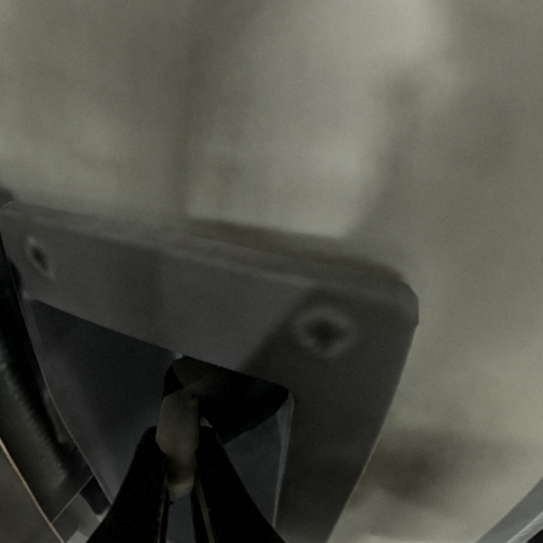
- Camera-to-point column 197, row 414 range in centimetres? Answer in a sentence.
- The distance from the camera to point column 197, row 414 is 8.6 centimetres.
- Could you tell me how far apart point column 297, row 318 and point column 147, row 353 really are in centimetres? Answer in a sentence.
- A string stretched from point column 297, row 318 to point column 147, row 353 would measure 7.7 centimetres.
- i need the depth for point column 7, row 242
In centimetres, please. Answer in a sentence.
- The camera sees point column 7, row 242 at a depth of 6.0 centimetres.
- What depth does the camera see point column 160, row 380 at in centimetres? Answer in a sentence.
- Point column 160, row 380 is at a depth of 12.2 centimetres.
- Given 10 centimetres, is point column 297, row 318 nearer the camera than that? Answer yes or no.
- yes
